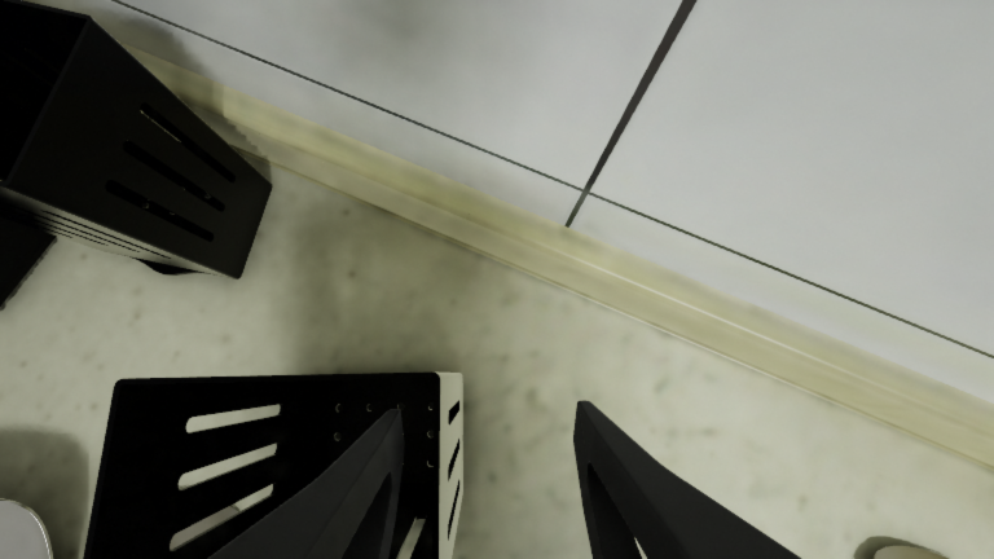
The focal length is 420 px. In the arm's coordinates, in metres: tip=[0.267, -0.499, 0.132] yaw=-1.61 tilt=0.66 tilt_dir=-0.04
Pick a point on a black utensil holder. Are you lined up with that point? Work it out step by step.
Black utensil holder: pixel (78, 194)
Spot straight below the gripper: (488, 396)
Gap right in the picture ~ -0.138 m
Gap up in the picture ~ 0.072 m
Picture right, in the arm's axes = (cos(yaw), sin(yaw)) = (cos(-1.61), sin(-1.61)) = (-0.039, -0.999)
Picture up, in the arm's axes = (-sin(yaw), cos(yaw)) = (0.999, -0.039)
Move = gap right * picture right + gap up * picture up = -0.138 * (-0.039, -0.999) + 0.072 * (0.999, -0.039) = (0.077, 0.135) m
New position = tip + move = (0.267, -0.499) + (0.077, 0.135) = (0.344, -0.364) m
Length of the move = sqrt(0.077**2 + 0.135**2) = 0.155 m
Lined up (within 0.02 m)? 0.155 >= 0.02, so no
